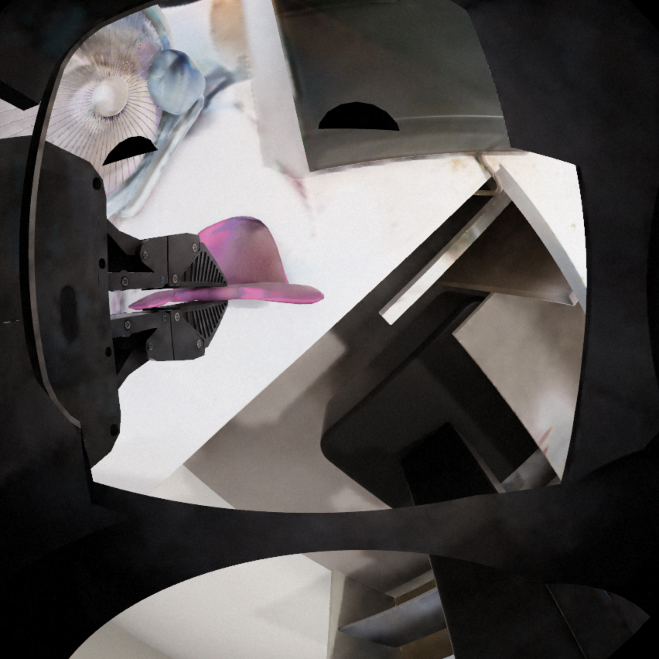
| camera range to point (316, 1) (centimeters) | 18 |
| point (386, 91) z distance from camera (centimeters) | 20 |
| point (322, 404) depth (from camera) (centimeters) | 110 |
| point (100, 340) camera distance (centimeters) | 7 |
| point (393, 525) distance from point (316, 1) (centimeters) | 37 |
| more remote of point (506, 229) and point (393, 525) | point (506, 229) |
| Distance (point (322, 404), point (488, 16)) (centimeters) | 113 |
